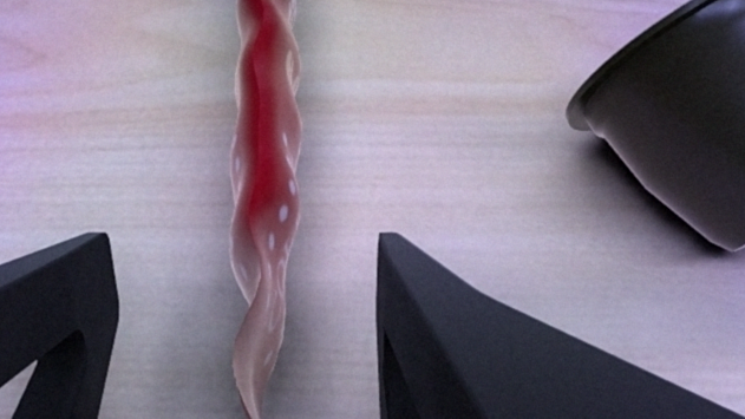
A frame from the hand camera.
### How much more must the gripper move forward for its fingers to be level with pixel column 631, row 167?
[A] 6.3 centimeters
[B] 3.0 centimeters
[B] 3.0 centimeters

### How much space is there between your fingertips and pixel column 505, row 52?
[A] 9.4 centimeters
[B] 17.5 centimeters
[C] 32.5 centimeters
[D] 60.5 centimeters
[A] 9.4 centimeters

### Gripper needs to face pixel column 631, row 167. What's the shift across and up/down?
[A] 6.5 centimeters right, 0.1 centimeters up
[B] 6.5 centimeters left, 0.1 centimeters up
[A] 6.5 centimeters right, 0.1 centimeters up

